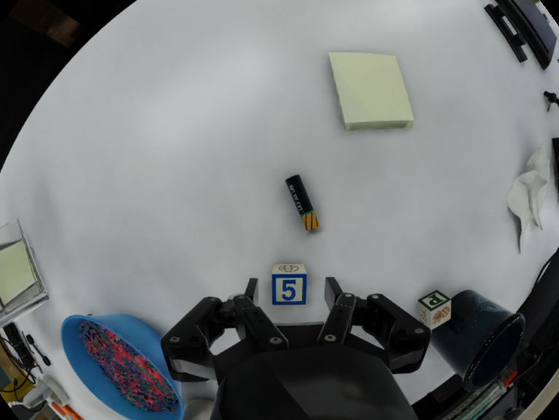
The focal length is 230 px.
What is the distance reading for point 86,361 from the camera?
0.185m

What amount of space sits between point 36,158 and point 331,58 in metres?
0.433

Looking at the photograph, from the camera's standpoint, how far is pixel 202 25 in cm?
19.5

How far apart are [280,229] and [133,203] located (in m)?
0.158

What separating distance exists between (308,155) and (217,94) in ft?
0.358

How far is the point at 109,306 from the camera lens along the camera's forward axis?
22.2 centimetres

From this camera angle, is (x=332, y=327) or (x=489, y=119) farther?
(x=489, y=119)

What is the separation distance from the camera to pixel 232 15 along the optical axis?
0.636 ft

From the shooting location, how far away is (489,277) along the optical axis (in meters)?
0.221

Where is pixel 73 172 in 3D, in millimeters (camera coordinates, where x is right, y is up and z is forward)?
(-262, 48, 208)

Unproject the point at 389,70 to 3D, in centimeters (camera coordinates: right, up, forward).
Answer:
(11.4, 14.5, 19.0)

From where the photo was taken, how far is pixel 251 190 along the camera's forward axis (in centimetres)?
21.1

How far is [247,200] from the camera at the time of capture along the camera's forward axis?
0.212 m

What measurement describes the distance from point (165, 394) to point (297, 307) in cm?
18.8

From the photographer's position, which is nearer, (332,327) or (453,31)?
(332,327)

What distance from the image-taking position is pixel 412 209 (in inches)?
8.37

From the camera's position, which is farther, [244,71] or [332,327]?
[244,71]
